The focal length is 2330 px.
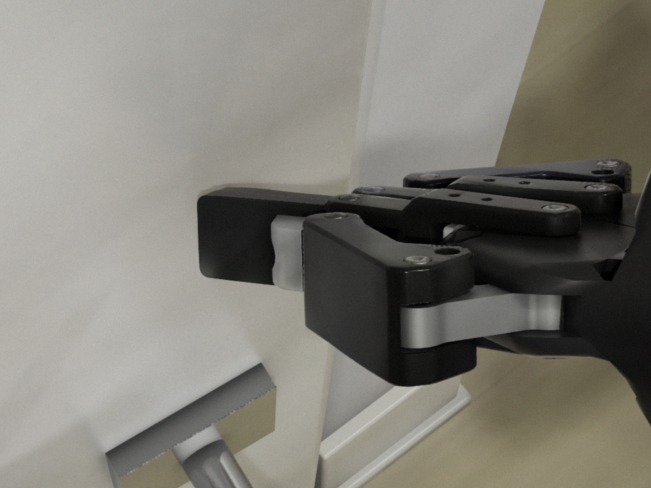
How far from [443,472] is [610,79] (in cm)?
35.7

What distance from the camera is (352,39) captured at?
57.9 centimetres

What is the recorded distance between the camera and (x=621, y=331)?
503 millimetres

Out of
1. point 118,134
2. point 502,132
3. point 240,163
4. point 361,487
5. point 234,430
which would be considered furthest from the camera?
point 361,487

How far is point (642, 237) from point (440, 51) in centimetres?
54.6

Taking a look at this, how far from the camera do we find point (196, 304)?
2.327 ft

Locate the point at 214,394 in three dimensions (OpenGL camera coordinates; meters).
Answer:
(-0.039, -0.053, -0.816)

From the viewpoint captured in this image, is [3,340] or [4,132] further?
[3,340]

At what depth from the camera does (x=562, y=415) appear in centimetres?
180.9

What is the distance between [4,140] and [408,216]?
0.327 ft

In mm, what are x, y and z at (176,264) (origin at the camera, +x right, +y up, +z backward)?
(-42, -6, -661)

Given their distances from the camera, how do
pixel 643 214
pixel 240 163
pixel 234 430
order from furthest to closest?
pixel 234 430 > pixel 240 163 > pixel 643 214

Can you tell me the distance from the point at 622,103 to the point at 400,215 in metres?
1.365

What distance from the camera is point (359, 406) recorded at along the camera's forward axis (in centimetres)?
163.1

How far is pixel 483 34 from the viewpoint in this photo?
1064 mm

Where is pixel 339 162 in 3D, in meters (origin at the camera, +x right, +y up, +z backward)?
(0.004, 0.023, -0.663)

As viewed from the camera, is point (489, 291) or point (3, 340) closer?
point (489, 291)

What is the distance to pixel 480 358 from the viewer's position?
182.1cm

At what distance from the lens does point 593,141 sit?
1.880 metres

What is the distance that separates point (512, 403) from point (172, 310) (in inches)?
44.53

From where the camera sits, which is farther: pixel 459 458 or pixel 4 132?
pixel 459 458

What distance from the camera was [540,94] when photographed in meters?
1.891

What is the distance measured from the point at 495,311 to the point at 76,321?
0.597ft
